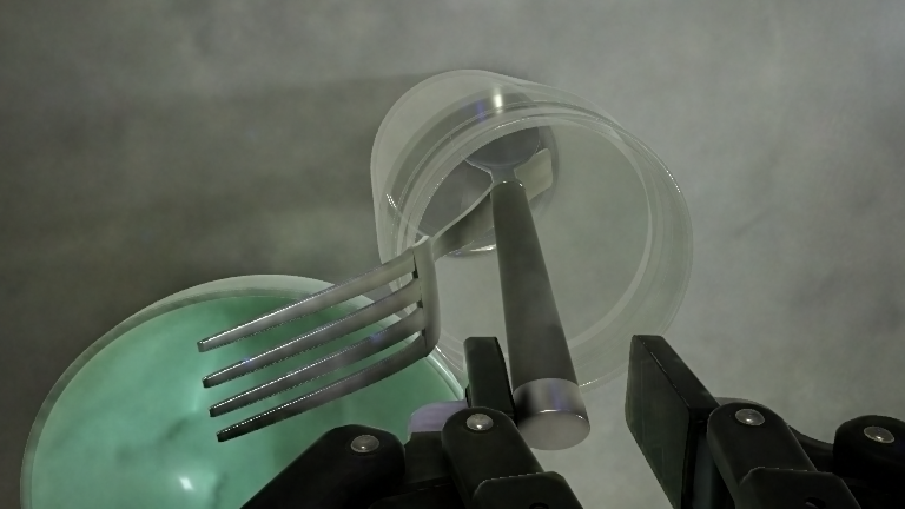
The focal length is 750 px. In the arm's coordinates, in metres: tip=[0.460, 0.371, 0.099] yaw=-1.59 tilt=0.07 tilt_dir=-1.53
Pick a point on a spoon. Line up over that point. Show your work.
Spoon: pixel (523, 269)
Spot straight below the gripper: (542, 343)
Gap right in the picture: about -0.002 m
Gap up in the picture: about 0.015 m
Picture right, in the arm's axes = (cos(yaw), sin(yaw)) = (cos(-1.59), sin(-1.59)) = (-0.019, -1.000)
Picture up, in the arm's axes = (-sin(yaw), cos(yaw)) = (1.000, -0.019)
Move = gap right * picture right + gap up * picture up = -0.002 * (-0.019, -1.000) + 0.015 * (1.000, -0.019) = (0.015, 0.002) m
Goal = tip + move = (0.460, 0.371) + (0.015, 0.002) = (0.475, 0.373) m
Length of the move = sqrt(0.015^2 + 0.002^2) = 0.015 m
Lined up before moving (within 0.02 m)? 0.015 < 0.02, so yes
